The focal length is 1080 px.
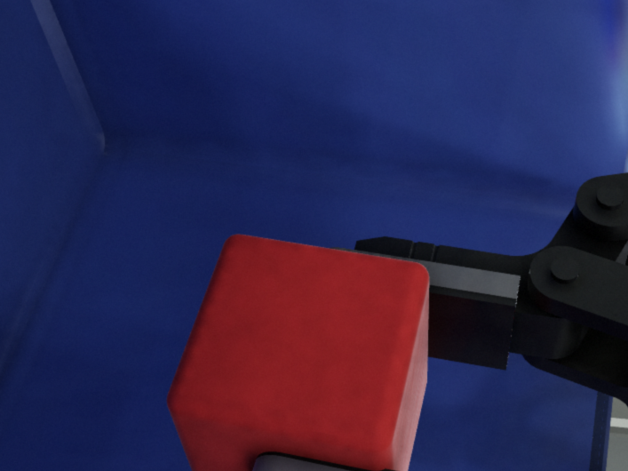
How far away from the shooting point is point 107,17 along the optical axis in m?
0.300

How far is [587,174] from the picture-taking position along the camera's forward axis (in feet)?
0.982

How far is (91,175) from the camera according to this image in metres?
0.338

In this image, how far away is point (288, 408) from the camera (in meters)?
0.168

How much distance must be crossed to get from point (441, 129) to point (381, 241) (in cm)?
10.4

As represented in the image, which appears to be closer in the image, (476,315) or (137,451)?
(476,315)

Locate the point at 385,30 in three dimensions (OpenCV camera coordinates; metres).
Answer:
(0.018, -0.052, 0.276)

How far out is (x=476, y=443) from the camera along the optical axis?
0.887 ft

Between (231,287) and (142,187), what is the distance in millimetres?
159

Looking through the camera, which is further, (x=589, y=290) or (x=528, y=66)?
(x=528, y=66)

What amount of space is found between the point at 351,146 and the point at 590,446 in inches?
4.32

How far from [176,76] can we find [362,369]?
0.536ft

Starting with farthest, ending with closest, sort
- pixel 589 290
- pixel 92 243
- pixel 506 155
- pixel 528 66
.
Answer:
pixel 92 243 → pixel 506 155 → pixel 528 66 → pixel 589 290

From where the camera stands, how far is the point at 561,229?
0.202m

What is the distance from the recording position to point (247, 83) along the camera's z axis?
307 millimetres

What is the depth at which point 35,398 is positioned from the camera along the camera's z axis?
296 millimetres

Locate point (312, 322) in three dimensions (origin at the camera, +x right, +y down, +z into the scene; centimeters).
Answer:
(0.0, 1.4, 17.8)
